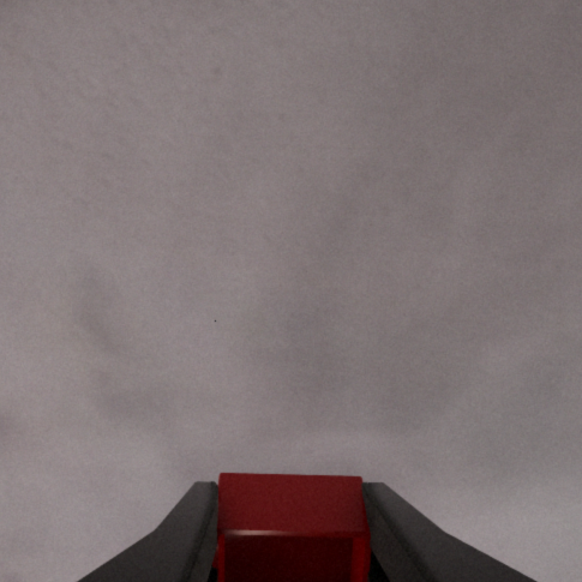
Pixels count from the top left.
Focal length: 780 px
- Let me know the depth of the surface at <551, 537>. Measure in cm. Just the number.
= 21.1
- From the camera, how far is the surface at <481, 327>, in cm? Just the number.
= 18.3
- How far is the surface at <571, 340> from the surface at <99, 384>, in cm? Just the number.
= 11.3
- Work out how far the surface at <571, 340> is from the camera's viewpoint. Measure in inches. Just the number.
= 7.3
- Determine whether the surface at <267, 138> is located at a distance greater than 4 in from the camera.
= Yes
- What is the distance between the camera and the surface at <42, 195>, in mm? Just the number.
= 168
